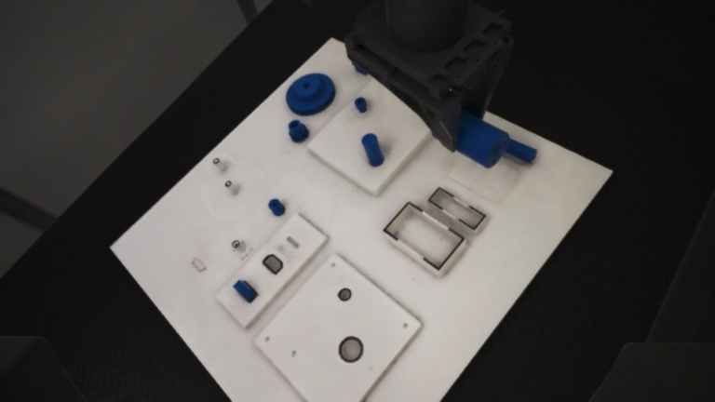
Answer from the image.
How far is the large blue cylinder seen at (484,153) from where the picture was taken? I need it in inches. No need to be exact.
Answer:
Approximately 14 in.
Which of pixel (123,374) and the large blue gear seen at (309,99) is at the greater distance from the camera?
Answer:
The large blue gear seen at (309,99).
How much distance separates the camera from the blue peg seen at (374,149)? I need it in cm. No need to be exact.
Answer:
Approximately 44 cm.
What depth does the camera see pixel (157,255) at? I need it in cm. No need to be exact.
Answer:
Approximately 49 cm.
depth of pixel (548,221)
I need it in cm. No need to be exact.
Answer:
Approximately 41 cm.
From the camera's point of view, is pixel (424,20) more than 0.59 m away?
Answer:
No.
